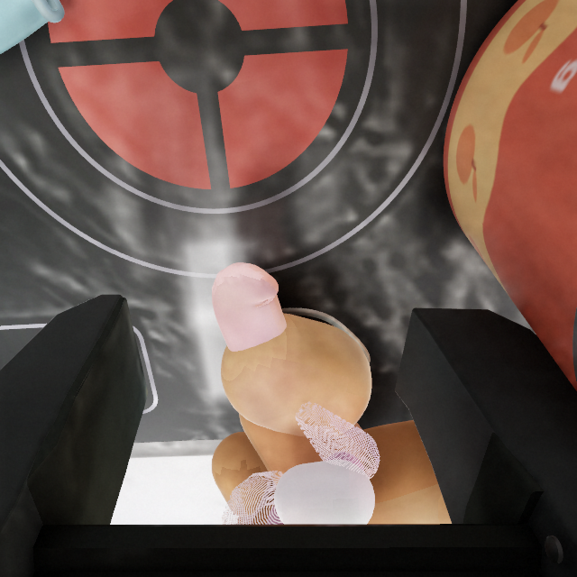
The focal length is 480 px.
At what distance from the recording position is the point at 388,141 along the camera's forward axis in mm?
91

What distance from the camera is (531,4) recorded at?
7.3 cm

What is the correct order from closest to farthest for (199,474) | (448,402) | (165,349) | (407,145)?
(448,402) < (407,145) < (165,349) < (199,474)

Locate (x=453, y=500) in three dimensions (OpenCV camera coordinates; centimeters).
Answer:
(2.4, 3.2, 7.2)

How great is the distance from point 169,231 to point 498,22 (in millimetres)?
72

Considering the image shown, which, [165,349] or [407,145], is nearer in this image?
[407,145]

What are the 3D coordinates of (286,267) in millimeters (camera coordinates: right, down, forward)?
(0, -5, 105)

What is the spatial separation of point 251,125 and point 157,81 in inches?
0.71

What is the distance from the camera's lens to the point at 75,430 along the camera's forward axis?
61 mm

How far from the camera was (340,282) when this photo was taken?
10.7cm

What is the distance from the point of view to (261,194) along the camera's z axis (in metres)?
0.10

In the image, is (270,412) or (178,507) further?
(178,507)

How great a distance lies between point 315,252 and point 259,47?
41 millimetres

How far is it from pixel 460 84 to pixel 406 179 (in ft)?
0.06

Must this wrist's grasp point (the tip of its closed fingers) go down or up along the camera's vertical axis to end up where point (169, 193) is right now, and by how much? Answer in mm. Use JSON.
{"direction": "up", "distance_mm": 31}

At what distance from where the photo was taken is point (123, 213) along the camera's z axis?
0.325 ft

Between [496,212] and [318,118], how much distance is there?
0.04 meters

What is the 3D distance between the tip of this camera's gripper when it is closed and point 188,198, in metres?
0.04

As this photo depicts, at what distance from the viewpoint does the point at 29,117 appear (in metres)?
0.09

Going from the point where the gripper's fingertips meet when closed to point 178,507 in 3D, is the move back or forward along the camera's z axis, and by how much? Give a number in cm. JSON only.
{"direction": "forward", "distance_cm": 6.4}

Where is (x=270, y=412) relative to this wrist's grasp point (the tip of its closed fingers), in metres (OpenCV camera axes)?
(-0.001, 0.012, 0.001)

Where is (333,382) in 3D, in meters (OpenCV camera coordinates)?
(0.009, 0.018, 0.092)

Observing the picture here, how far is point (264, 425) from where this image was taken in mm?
94

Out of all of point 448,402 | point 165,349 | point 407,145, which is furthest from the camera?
point 165,349

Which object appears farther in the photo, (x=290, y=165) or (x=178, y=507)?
(x=178, y=507)

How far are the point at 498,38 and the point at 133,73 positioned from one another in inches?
2.43

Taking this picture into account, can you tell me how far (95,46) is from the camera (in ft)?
0.27
